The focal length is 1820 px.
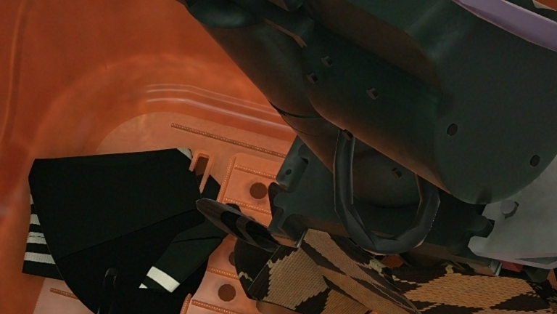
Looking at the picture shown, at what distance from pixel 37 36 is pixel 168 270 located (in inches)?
4.57

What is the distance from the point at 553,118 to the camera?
498 millimetres

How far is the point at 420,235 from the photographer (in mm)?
534

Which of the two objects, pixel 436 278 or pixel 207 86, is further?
pixel 207 86

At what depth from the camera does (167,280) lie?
786 mm

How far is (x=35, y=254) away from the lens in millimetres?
804

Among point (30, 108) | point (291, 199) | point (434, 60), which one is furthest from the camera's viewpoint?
point (30, 108)

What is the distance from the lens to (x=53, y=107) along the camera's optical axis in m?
0.815

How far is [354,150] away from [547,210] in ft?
0.205

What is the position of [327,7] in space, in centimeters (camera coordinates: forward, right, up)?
(48.7, 1.3, 4.0)

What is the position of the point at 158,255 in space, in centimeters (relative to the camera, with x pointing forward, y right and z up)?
(79.5, -5.3, -4.3)

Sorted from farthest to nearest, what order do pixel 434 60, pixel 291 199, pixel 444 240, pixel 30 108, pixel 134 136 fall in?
pixel 134 136 > pixel 30 108 > pixel 291 199 > pixel 444 240 > pixel 434 60

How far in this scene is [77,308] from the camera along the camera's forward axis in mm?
806

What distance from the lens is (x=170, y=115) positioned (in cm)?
84.1

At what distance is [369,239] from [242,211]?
27.6 centimetres

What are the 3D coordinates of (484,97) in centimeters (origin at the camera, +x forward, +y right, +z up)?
(47.6, 5.4, 1.6)

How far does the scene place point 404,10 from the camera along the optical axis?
1.511 ft

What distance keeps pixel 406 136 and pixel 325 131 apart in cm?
8.4

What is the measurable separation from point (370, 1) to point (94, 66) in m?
0.369

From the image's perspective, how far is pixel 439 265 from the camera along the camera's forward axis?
2.163ft

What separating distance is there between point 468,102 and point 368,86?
2.9cm

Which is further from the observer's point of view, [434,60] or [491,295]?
[491,295]

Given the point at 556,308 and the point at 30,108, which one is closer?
the point at 556,308
